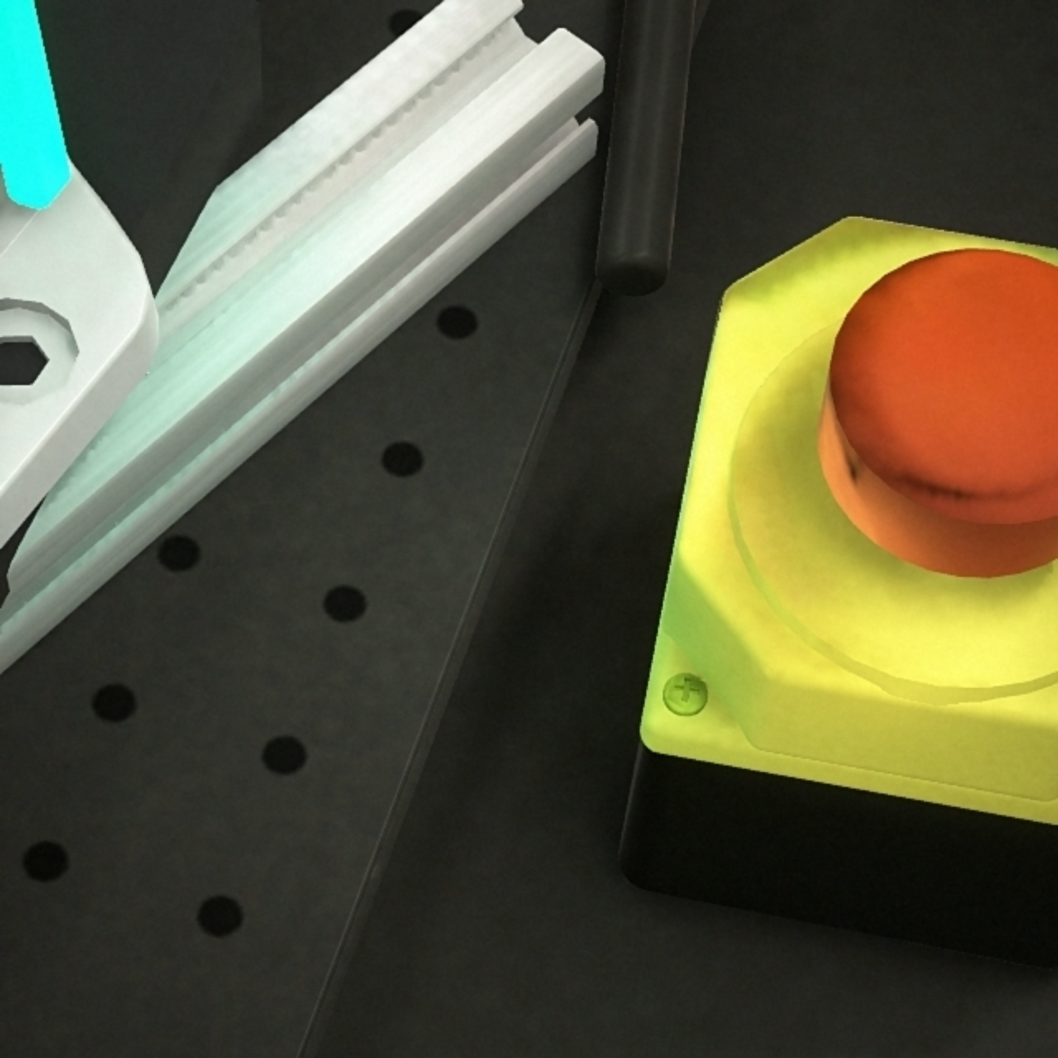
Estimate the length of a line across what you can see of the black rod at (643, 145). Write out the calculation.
True size ≈ 1.1 cm
Edge pixels: (610, 142), (680, 150)
Apparent size = sqrt((680 - 610)^2 + (150 - 142)^2) = 70 px
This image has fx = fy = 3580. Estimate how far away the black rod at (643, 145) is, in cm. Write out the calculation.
Distance = focal length * true size / apparent size = 3580 * 1.1 / 70 = 56.3 cm
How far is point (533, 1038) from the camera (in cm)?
50.0
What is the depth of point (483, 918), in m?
0.51
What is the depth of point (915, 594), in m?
0.46
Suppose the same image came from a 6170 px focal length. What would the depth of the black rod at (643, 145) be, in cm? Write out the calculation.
Distance = focal length * true size / apparent size = 6170 * 1.1 / 70 = 97.0 cm
